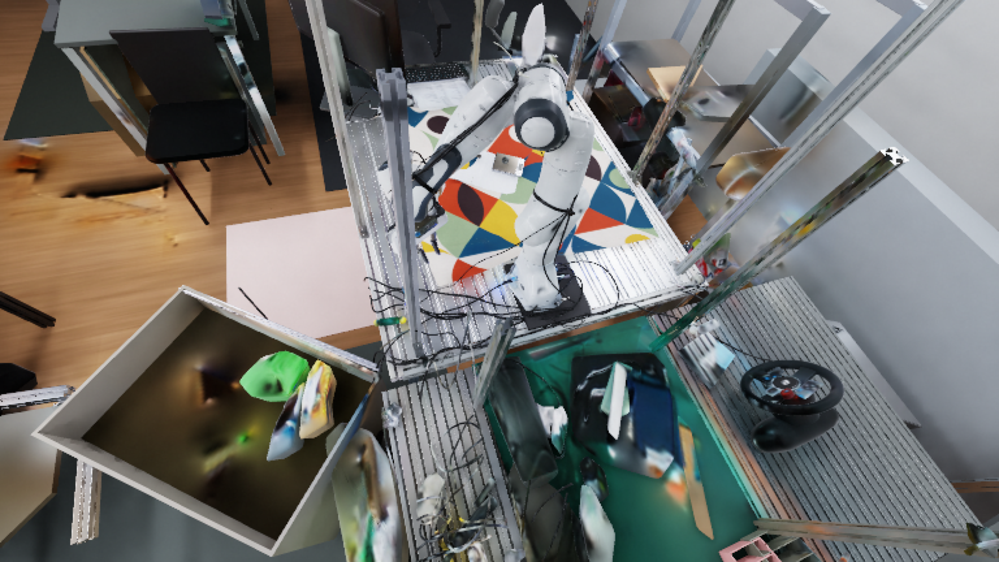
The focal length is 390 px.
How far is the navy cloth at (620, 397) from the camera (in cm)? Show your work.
Physical size ≈ 35.5 cm
Edges: (619, 353), (624, 469)
Apparent size = √((624 − 619)² + (469 − 353)²) = 116 px
Distance = focal length × physical size / apparent size = 390 × 35.5 / 116 = 119.4 cm
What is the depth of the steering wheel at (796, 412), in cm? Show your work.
Physical size ≈ 25.6 cm
Edges: (786, 359), (803, 444)
Apparent size = √((803 − 786)² + (444 − 359)²) = 87 px
Distance = focal length × physical size / apparent size = 390 × 25.6 / 87 = 114.8 cm
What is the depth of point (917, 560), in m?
1.14
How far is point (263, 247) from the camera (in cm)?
214.2
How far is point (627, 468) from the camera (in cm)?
114.9
